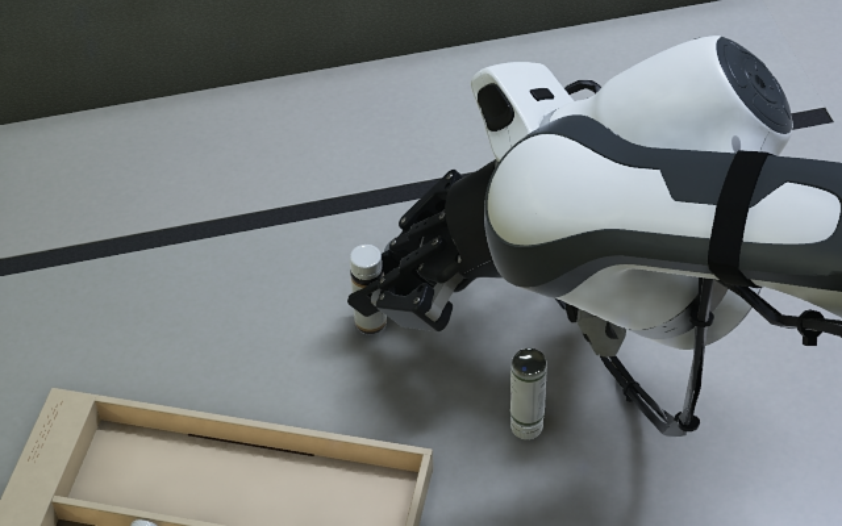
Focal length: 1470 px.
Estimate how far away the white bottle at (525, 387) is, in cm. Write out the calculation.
Physical size ≈ 2.4 cm
Opposite edges: (510, 387), (545, 387)
Apparent size = 545 − 510 = 35 px
Distance = focal length × physical size ÷ apparent size = 1470 × 2.4 ÷ 35 = 100.8 cm
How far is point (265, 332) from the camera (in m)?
1.117
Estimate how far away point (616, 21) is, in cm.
133.6
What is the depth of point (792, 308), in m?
1.115
